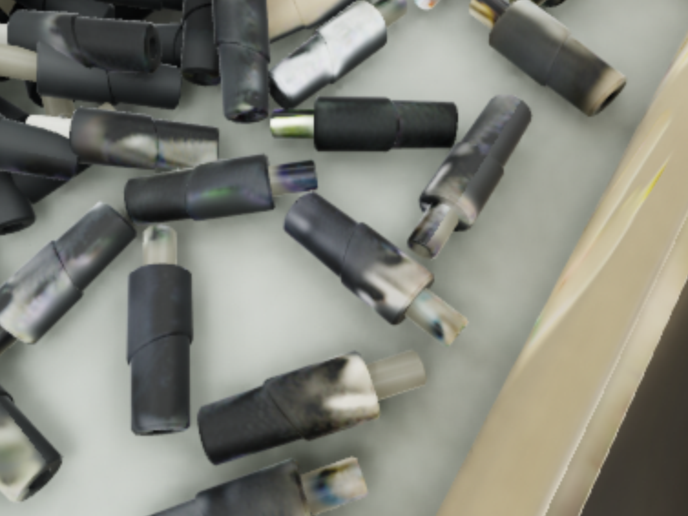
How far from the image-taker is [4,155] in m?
0.142

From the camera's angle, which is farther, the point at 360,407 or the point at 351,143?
the point at 351,143

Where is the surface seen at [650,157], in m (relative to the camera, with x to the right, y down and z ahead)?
(0.071, -0.023, 0.130)

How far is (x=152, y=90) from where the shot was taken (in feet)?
0.555

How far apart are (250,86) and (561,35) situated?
0.098 meters

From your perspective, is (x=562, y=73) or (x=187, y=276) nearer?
(x=187, y=276)

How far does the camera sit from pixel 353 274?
143 mm

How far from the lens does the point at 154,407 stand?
0.127 m

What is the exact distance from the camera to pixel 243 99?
16.2 cm

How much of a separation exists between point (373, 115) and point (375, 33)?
3.7 cm

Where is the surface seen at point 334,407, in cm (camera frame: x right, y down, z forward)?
(-0.2, 3.6, 12.7)

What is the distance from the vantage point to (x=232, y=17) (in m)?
0.162

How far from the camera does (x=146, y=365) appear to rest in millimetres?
131

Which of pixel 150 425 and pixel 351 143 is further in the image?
pixel 351 143

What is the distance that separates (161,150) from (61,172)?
0.030m

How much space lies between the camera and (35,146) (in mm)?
146

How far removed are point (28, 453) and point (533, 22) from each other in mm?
191
